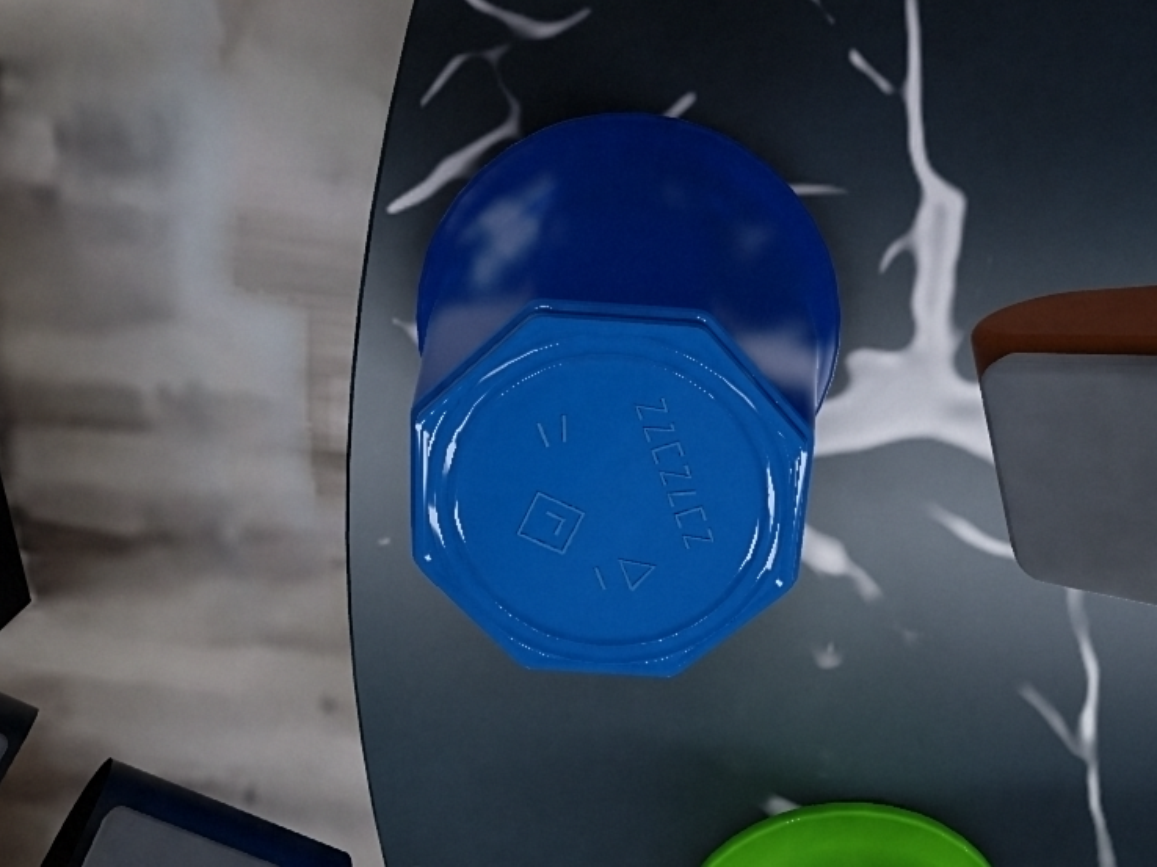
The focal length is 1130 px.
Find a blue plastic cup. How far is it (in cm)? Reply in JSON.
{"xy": [573, 270], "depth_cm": 13.2}
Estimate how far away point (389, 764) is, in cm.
23.3
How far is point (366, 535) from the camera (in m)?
0.22
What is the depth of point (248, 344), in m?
0.94
